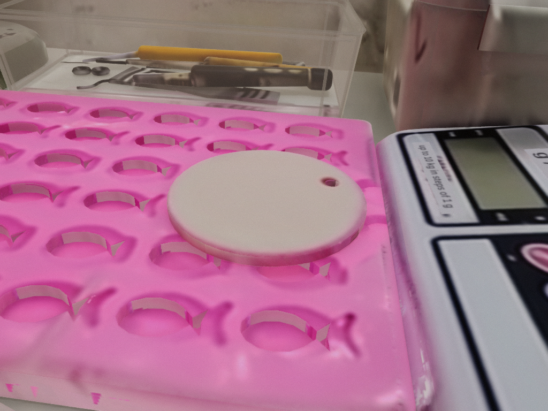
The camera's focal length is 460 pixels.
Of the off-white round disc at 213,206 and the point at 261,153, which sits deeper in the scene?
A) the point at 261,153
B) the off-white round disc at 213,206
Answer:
A
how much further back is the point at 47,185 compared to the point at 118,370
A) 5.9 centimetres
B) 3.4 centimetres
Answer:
A
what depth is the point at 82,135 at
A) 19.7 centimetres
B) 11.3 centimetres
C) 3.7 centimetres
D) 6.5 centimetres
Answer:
A
